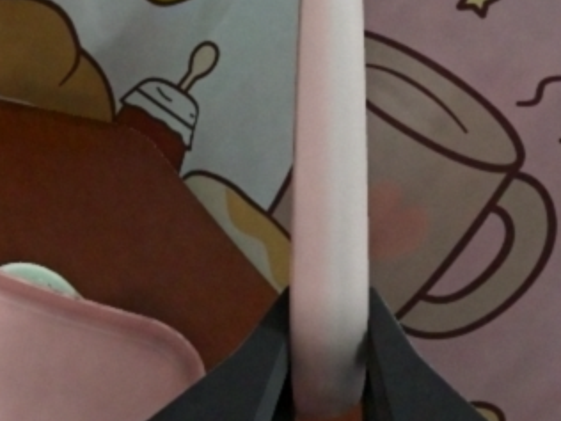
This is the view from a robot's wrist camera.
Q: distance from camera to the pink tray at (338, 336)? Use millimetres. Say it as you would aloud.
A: eighty-two millimetres
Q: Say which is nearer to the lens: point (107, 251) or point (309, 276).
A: point (309, 276)
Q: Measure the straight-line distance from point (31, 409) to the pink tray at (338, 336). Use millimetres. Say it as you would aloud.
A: one hundred seventy-seven millimetres
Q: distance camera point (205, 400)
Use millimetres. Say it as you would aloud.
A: sixty-one millimetres
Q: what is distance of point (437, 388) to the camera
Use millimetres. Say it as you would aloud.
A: sixty-one millimetres
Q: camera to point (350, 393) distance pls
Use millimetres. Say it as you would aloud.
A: eighty-eight millimetres
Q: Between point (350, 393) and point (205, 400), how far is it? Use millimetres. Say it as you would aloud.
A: thirty-eight millimetres
